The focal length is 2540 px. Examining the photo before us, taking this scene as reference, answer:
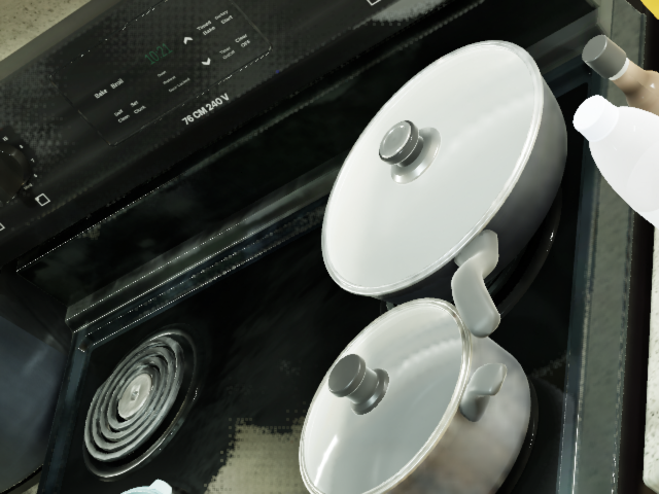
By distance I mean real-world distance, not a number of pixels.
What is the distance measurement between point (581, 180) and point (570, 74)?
133mm

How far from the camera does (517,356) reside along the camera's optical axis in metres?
2.152

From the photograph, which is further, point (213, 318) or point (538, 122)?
point (213, 318)

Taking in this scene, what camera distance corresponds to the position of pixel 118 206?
262.2 centimetres

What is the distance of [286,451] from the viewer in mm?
2335

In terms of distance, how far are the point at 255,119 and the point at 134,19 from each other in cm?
17.6

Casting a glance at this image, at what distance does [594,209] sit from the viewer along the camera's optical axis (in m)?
2.167

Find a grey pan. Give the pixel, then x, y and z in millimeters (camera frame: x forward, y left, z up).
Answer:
(495, 254), at (2131, -140, -6)

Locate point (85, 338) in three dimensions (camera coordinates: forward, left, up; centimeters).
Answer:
(272.1, 26.1, -9.8)

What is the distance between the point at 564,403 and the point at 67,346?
0.828 m

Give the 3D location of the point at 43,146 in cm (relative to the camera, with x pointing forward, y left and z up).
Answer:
(253.9, 28.6, 10.0)

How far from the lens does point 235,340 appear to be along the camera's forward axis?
8.232 feet

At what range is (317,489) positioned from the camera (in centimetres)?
207.5

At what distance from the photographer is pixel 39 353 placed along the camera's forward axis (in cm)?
271.4

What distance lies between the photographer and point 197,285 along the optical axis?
2620mm

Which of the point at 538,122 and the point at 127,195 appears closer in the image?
the point at 538,122

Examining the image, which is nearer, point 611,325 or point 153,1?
point 611,325

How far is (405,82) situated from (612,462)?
521 mm
